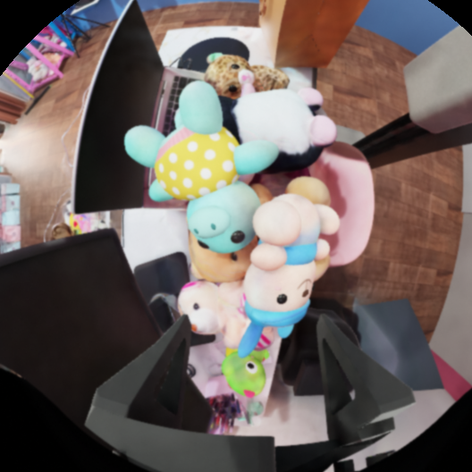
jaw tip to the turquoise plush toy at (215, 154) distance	16.1 cm
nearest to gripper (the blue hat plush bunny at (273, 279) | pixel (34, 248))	the blue hat plush bunny at (273, 279)
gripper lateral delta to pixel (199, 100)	left: 5.0 cm
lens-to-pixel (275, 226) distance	18.8 cm
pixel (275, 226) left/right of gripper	right
